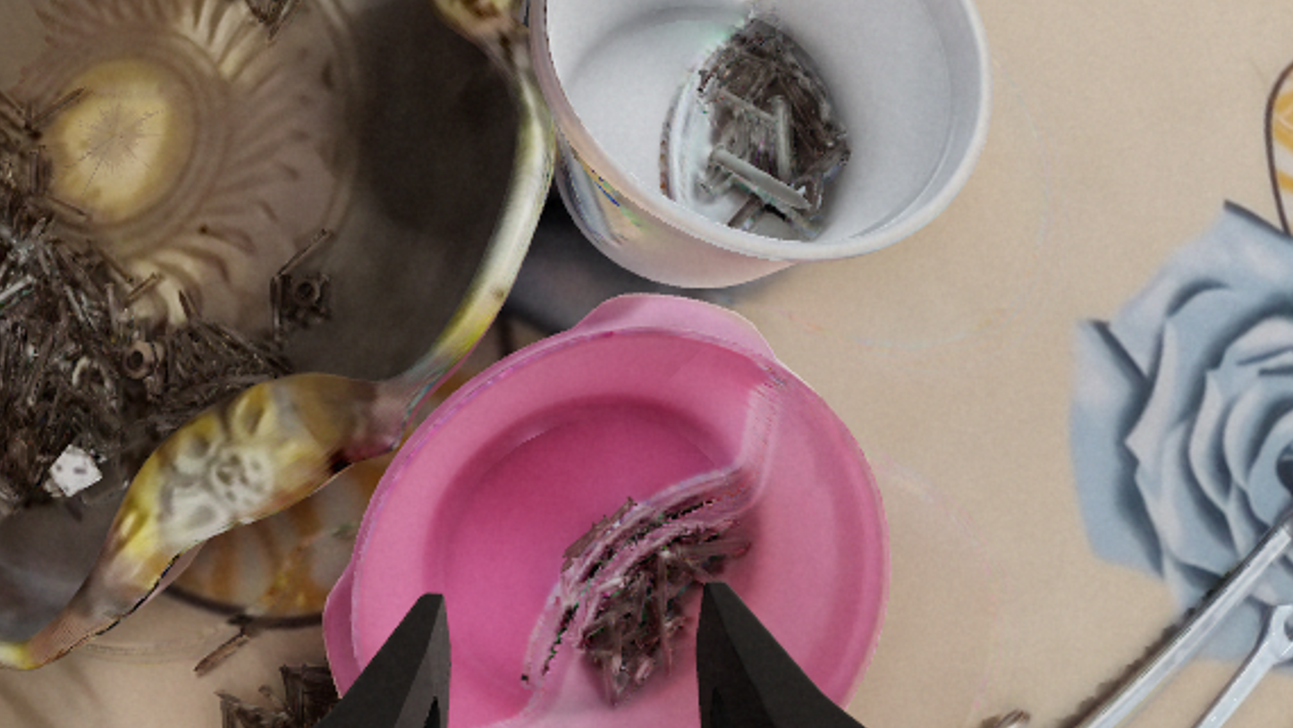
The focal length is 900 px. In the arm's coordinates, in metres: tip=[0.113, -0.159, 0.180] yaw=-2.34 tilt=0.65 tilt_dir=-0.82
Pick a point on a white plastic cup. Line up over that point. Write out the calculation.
White plastic cup: pixel (645, 12)
Going straight down, the gripper lands at: (549, 543)
Error right in the picture ~ 0.030 m
Error up in the picture ~ 0.166 m
Picture right, in the arm's axes = (cos(yaw), sin(yaw)) = (cos(-2.34), sin(-2.34)) = (-0.696, -0.718)
Picture up, in the arm's axes = (-sin(yaw), cos(yaw)) = (0.718, -0.696)
Move = error right * picture right + error up * picture up = 0.030 * (-0.696, -0.718) + 0.166 * (0.718, -0.696) = (0.098, -0.137) m
New position = tip + move = (0.113, -0.159) + (0.098, -0.137) = (0.211, -0.296) m
Distance to move = sqrt(0.098**2 + (-0.137)**2) = 0.168 m
Lined up to begin with (within 0.02 m)? 0.168 >= 0.02, so no
